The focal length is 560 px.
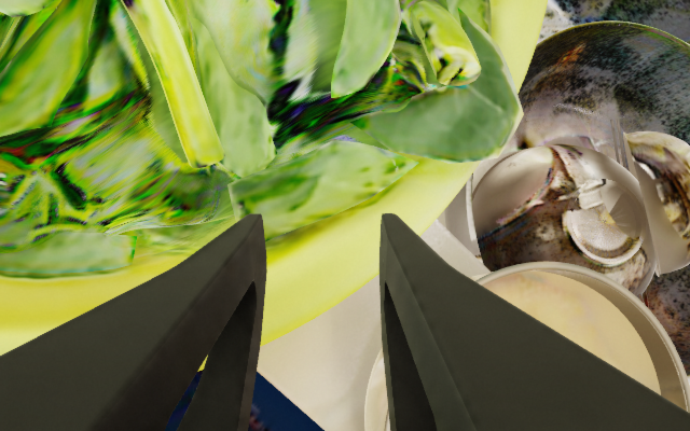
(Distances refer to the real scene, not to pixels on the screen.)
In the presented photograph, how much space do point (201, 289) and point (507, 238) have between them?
0.418 metres

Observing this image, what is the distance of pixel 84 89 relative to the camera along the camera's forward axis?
166 mm

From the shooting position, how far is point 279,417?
0.332m

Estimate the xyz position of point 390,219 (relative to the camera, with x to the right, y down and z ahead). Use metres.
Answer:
(0.009, 0.001, 0.107)

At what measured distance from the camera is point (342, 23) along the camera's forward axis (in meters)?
0.162

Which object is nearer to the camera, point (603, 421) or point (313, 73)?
point (603, 421)

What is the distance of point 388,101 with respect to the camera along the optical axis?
173mm

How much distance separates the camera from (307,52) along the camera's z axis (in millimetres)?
172

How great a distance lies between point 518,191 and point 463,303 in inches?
16.60

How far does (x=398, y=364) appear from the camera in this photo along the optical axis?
9.9cm

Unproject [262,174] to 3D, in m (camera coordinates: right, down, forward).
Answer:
(-0.028, -0.014, 0.186)

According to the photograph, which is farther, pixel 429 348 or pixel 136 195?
pixel 136 195

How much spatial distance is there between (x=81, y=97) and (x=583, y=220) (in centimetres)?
39.0

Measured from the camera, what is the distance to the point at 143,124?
0.597ft

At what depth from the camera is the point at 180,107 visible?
166 mm

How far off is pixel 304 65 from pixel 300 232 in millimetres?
56

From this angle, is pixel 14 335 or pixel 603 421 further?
pixel 14 335
